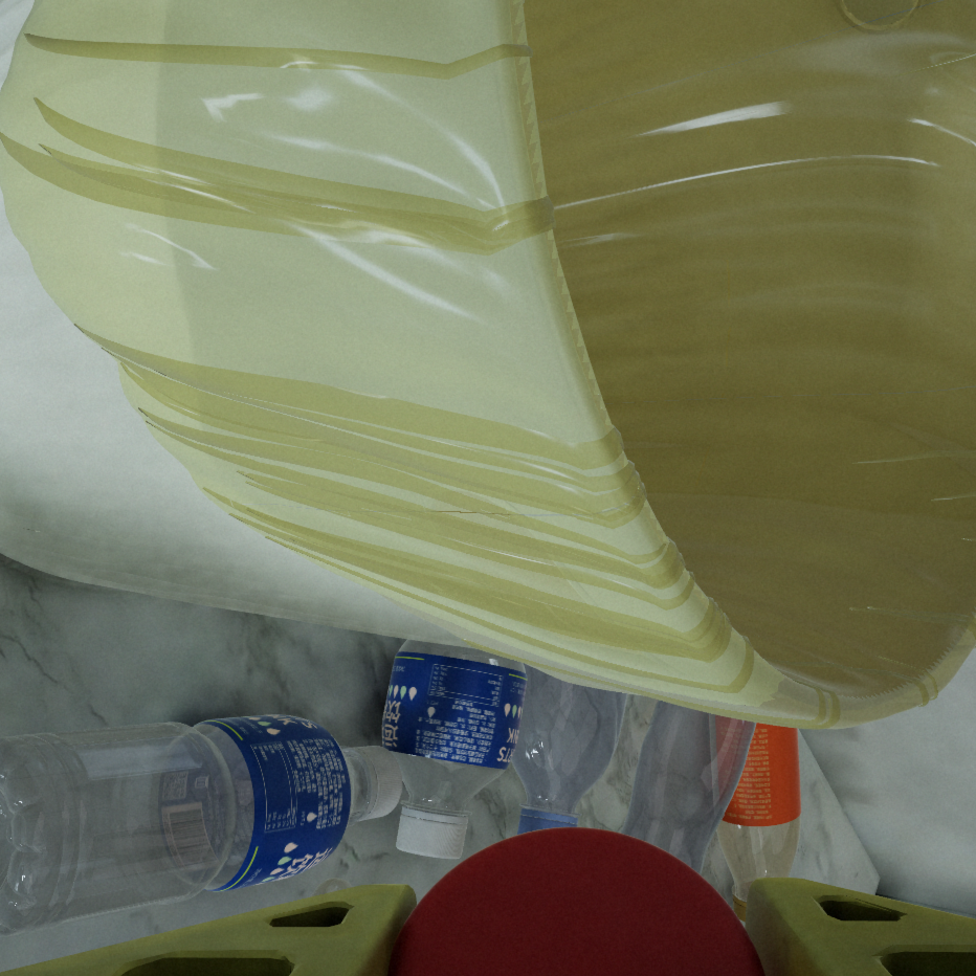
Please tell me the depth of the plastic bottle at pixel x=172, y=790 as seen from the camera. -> 0.38 meters
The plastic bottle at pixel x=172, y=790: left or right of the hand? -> Left
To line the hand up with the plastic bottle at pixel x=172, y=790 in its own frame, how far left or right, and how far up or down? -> 0.13 meters left, then 0.15 meters down
